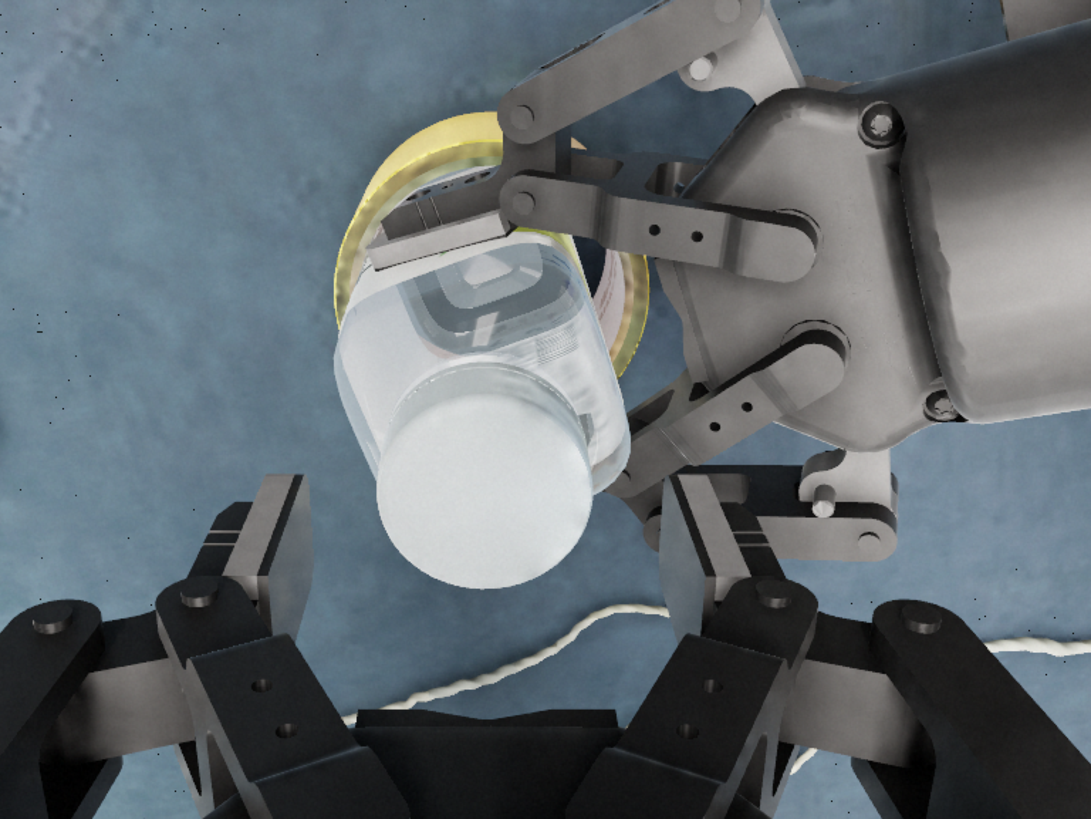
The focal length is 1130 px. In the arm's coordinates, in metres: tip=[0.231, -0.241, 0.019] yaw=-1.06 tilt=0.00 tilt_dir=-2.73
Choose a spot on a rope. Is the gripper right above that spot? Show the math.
Rope: pixel (1047, 646)
Spot straight below the gripper: (485, 501)
Gap right in the image ≈ 0.213 m
Gap up in the image ≈ -0.152 m
Image right, in the arm's axes = (cos(yaw), sin(yaw)) = (cos(-1.06), sin(-1.06)) = (0.489, -0.872)
Image up, in the arm's axes = (-sin(yaw), cos(yaw)) = (0.872, 0.489)
Move = gap right × image right + gap up × image up = 0.213 × (0.489, -0.872) + (-0.152) × (0.872, 0.489) = (-0.028, -0.260) m
Goal = tip + move = (0.231, -0.241) + (-0.028, -0.260) = (0.203, -0.501) m
Length of the move = √((-0.028)² + (-0.260)²) = 0.262 m
Lined up (within 0.02 m)? 0.262 ≥ 0.02, so no
